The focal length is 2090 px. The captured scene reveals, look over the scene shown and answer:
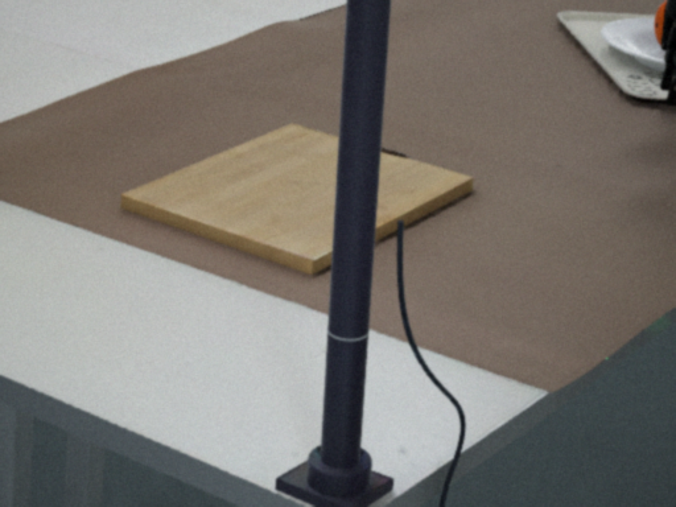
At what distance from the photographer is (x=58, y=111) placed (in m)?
2.410

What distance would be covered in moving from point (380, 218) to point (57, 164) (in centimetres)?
36.4

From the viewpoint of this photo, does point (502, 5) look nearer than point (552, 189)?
No

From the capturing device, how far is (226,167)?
7.324ft

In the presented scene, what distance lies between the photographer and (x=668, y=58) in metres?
2.604

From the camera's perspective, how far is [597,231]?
2.207 meters

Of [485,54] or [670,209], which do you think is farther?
[485,54]

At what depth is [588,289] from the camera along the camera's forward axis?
205.7cm

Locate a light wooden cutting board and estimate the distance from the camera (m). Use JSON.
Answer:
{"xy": [255, 190], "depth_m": 2.175}

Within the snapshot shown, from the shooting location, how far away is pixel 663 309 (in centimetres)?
203.1

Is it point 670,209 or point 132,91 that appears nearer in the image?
point 670,209

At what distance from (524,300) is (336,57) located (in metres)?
0.762

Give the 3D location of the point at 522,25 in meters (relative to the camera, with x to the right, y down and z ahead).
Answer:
(0.258, -0.319, 2.919)

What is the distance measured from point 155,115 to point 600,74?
64.7 cm

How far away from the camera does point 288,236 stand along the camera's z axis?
2.065m

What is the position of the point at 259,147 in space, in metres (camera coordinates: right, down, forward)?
(-0.087, -0.117, 2.300)

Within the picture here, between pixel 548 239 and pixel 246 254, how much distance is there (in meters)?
0.331

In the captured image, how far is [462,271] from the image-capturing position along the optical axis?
2.070m
